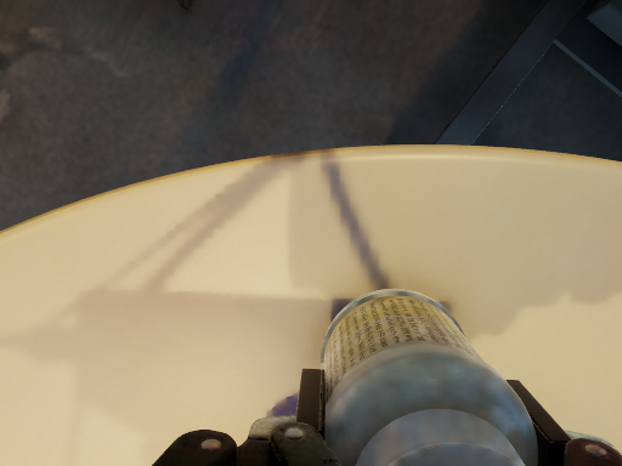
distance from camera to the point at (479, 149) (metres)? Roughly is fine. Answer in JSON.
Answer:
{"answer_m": 0.19}
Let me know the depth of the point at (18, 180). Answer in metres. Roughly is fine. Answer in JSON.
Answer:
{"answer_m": 1.27}
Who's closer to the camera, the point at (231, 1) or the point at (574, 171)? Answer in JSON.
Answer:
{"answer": "point at (574, 171)"}
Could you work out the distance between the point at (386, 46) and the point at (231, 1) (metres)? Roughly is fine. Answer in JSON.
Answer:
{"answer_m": 0.39}
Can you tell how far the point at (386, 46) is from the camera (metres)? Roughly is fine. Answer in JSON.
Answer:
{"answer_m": 1.20}
